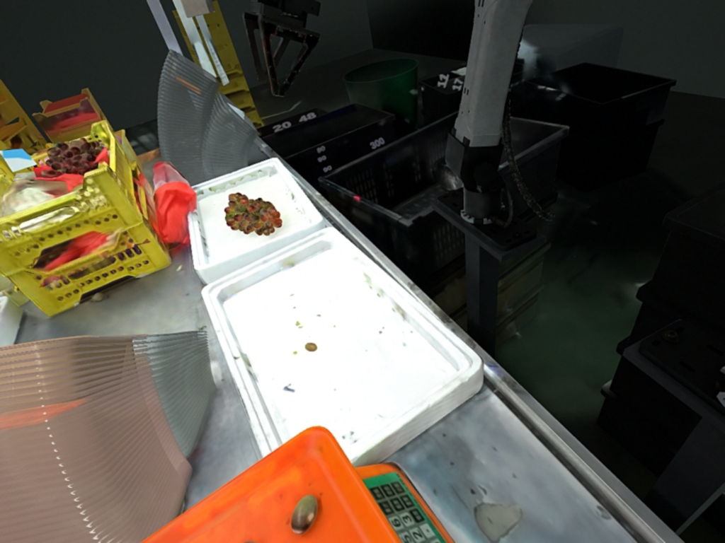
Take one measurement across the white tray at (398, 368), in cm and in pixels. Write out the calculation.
Actual size ≈ 30.0 cm
Edges: (240, 399), (426, 309)
Apparent size = √((426 − 240)² + (399 − 309)²) = 207 px
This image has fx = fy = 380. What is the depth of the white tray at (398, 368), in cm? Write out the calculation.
Distance = focal length × actual size / apparent size = 380 × 30.0 / 207 = 55.1 cm
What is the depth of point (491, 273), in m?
0.74
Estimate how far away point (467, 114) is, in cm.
54.6
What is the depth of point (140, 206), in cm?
96.6
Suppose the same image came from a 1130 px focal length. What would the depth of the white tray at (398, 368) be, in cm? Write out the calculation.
Distance = focal length × actual size / apparent size = 1130 × 30.0 / 207 = 163.8 cm
